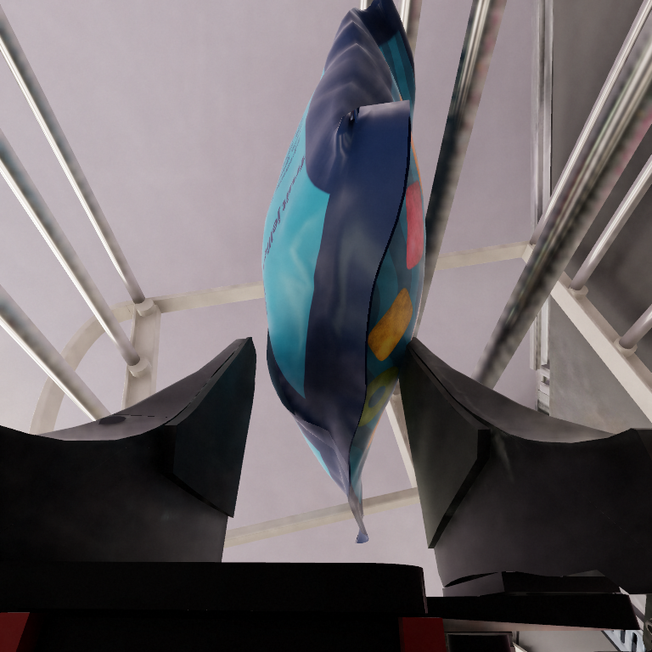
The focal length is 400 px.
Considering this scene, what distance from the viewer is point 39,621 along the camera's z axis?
2.9 centimetres

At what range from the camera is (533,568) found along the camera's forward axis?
61 mm

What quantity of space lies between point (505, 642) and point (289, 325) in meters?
0.07

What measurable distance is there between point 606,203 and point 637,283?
0.07 metres

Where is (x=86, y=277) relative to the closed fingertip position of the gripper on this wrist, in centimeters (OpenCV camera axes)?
(-12.4, -2.7, 6.3)

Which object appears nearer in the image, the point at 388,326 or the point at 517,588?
the point at 517,588

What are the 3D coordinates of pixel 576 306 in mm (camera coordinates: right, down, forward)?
(186, -15, 301)

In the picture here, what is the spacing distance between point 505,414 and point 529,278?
0.136 ft

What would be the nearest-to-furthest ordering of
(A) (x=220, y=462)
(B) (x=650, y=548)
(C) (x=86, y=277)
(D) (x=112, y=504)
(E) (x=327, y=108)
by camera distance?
(B) (x=650, y=548) < (D) (x=112, y=504) < (E) (x=327, y=108) < (A) (x=220, y=462) < (C) (x=86, y=277)

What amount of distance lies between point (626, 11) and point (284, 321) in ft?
1.09

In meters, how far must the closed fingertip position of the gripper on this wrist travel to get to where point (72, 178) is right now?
0.18

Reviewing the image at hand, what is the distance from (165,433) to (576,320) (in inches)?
12.42

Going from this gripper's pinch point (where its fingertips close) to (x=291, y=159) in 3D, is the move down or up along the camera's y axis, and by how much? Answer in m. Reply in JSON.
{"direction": "up", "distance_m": 0.043}

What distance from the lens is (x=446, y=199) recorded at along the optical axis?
146mm

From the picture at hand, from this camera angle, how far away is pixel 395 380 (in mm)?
147

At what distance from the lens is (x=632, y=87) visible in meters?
0.07

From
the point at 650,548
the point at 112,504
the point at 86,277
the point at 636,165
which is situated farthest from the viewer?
the point at 636,165

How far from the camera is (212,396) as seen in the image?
10.1 cm

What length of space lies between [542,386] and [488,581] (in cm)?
41.2

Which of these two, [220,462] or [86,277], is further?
[86,277]

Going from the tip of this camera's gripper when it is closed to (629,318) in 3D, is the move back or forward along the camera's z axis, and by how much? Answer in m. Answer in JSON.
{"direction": "forward", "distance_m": 0.153}

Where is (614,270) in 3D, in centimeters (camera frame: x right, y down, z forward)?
(21.7, -4.2, 30.5)

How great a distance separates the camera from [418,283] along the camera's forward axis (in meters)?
0.12

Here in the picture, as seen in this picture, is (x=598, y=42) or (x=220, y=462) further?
(x=598, y=42)

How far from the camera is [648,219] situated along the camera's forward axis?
0.27 meters

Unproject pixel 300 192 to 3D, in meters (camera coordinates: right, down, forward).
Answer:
(-0.005, -0.027, 0.082)

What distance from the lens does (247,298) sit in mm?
323
